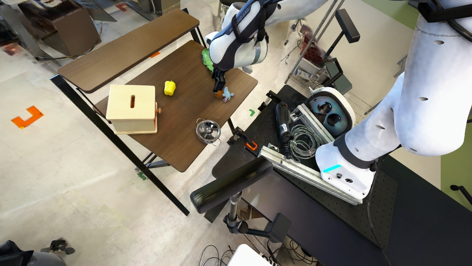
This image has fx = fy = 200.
What's the grasp width for the silver pot lid seen at <208, 126>? Tell me briefly. Just about 96 millimetres.
